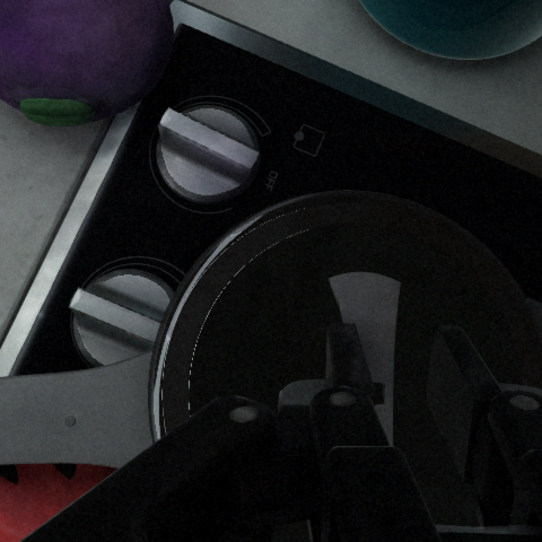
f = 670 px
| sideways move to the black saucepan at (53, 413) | 3.6 in to the left |
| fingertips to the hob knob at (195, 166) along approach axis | 4.4 in |
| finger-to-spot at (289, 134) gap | 5.5 in |
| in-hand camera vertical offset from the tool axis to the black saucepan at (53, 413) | 0.8 in down |
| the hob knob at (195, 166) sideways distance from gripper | 2.4 in to the left |
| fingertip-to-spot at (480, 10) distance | 5.9 in |
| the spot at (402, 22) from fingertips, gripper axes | 0.8 in to the right / 3.3 in up / 5.5 in forward |
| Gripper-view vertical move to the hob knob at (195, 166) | Up |
